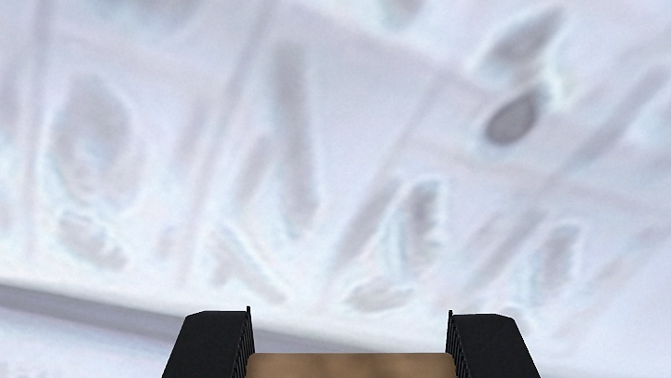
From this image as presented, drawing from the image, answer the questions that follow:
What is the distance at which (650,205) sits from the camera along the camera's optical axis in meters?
0.12

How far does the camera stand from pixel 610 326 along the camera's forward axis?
0.15m

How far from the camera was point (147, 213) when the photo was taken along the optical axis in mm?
122

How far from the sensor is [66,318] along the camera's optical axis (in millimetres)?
146

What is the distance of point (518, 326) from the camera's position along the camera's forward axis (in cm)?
14.8

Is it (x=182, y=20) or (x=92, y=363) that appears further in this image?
(x=92, y=363)

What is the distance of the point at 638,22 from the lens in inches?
3.80

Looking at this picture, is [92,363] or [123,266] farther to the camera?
[92,363]

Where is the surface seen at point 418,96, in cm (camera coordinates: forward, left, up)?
(10.5, -1.5, 1.7)

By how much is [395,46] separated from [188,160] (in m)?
0.05

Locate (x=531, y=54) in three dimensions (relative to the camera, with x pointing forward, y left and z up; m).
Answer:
(0.100, -0.034, 0.023)

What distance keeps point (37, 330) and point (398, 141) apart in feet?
0.35

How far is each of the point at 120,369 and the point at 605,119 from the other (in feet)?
0.45

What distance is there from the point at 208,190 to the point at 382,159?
36 millimetres

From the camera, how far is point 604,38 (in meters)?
0.10

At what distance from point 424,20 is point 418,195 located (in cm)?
3.8

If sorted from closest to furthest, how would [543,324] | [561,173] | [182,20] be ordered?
[182,20]
[561,173]
[543,324]

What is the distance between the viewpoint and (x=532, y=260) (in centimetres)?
13.2

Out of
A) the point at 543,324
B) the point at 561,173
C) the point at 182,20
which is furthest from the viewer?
the point at 543,324

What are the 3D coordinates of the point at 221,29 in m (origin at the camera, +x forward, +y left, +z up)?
(0.097, 0.019, 0.027)

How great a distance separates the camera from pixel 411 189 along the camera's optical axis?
0.12m

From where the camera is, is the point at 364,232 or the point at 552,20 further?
the point at 364,232

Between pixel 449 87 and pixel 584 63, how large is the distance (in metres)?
0.02
